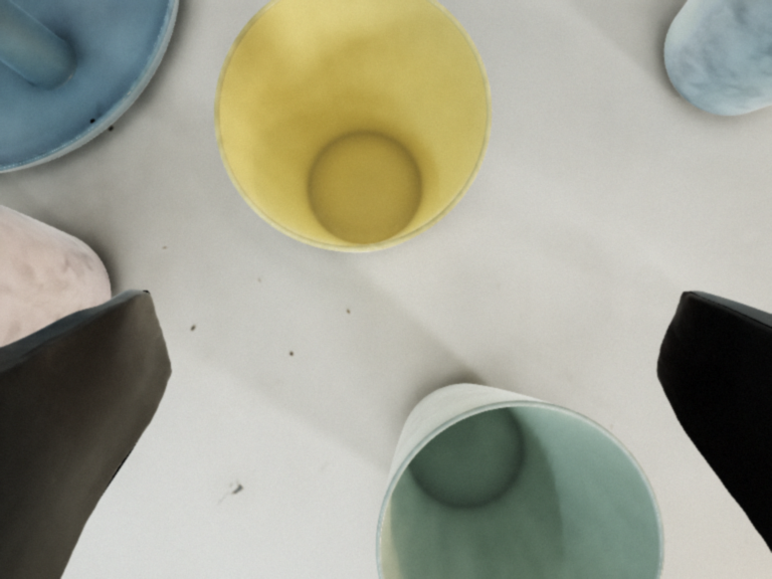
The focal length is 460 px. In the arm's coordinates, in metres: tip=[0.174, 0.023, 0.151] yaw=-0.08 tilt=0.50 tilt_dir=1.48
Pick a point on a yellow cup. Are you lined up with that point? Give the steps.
Yellow cup: pixel (366, 88)
Going straight down, the gripper lands at: (398, 317)
Error right in the picture ≈ -0.013 m
Error up in the picture ≈ 0.088 m
Picture right, in the arm's axes = (cos(yaw), sin(yaw)) = (cos(-0.08), sin(-0.08)) = (0.997, -0.080)
Picture up, in the arm's axes = (-sin(yaw), cos(yaw)) = (0.080, 0.997)
Move = error right × picture right + error up × picture up = -0.013 × (0.997, -0.080) + 0.088 × (0.080, 0.997) = (-0.006, 0.089) m
Goal = tip + move = (0.174, 0.023) + (-0.006, 0.089) = (0.168, 0.112) m
Distance to move = √((-0.006)² + 0.089²) = 0.089 m
Lined up (within 0.02 m)? 0.089 ≥ 0.02, so no
